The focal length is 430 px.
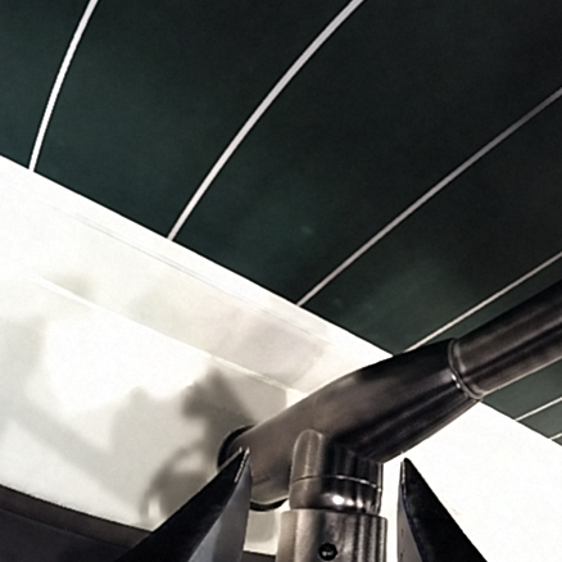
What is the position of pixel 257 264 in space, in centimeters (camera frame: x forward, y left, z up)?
(21.5, 1.2, 0.8)

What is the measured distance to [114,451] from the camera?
184mm

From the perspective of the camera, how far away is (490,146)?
15.5 centimetres

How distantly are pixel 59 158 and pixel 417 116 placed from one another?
0.495 feet

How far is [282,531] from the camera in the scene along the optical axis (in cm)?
13.7

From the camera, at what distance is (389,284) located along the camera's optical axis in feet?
0.712

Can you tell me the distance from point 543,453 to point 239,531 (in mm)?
379

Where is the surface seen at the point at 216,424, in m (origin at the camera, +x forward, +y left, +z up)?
(0.226, 0.037, -0.077)

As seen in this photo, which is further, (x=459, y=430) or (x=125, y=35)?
(x=459, y=430)

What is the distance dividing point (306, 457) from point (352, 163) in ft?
0.385

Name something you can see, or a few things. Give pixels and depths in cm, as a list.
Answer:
- faucet handle [348,549]: 12.2 cm

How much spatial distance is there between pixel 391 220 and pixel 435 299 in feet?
0.198

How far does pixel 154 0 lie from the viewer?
0.127 metres

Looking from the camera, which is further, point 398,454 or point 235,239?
point 235,239

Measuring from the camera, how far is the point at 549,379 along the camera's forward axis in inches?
10.60

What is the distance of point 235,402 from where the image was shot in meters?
0.242

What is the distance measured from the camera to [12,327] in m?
0.188
